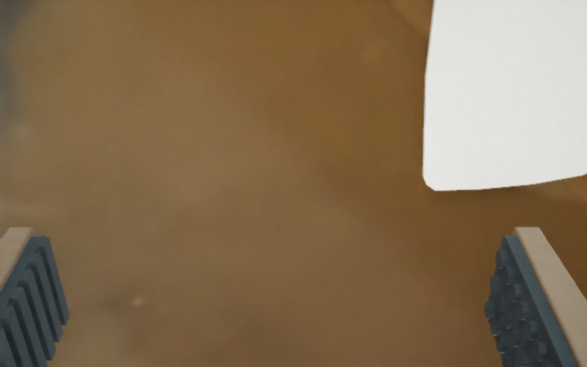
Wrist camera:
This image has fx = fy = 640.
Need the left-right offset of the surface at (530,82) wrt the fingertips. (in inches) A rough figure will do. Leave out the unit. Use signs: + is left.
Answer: -2
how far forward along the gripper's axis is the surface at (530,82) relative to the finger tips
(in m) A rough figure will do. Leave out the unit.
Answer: 0.04
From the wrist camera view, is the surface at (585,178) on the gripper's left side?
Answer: No
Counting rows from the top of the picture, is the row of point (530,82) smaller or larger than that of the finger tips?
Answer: Smaller
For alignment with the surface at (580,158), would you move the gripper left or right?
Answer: right
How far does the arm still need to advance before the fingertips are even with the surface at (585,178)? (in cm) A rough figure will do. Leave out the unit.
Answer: 4
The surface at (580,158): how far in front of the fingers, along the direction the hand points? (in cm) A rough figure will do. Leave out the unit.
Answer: 4
